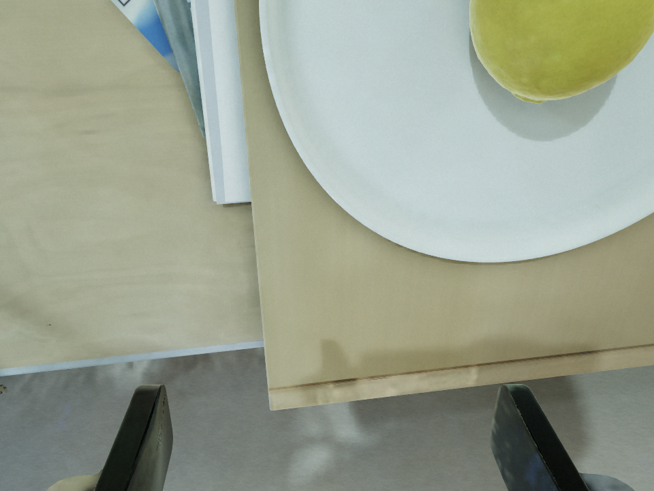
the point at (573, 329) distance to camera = 36.7 cm
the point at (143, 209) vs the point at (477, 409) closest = The point at (143, 209)
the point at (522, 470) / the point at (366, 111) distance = 17.6 cm
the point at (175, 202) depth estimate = 30.9 cm
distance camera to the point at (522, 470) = 12.5 cm
